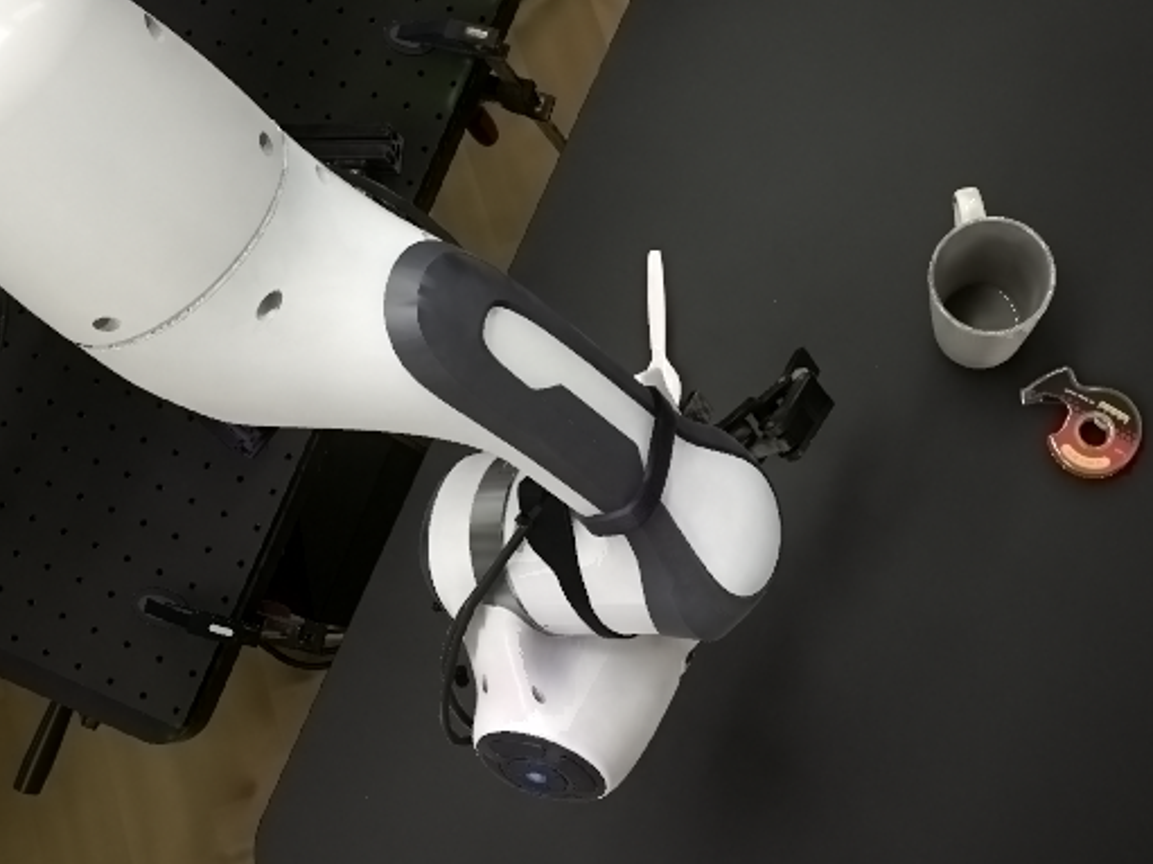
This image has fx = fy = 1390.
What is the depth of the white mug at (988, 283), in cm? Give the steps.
Actual size ≈ 8.3 cm
Opposite edges: (930, 262), (1046, 304)
Size in the image = √((1046 - 930)² + (304 - 262)²) = 123 px
Distance from the camera = focal length · actual size / size in the image = 1390 · 8.3 / 123 = 93.8 cm
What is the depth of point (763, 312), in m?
1.093
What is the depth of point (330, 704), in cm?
107.6
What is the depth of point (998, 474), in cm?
104.5
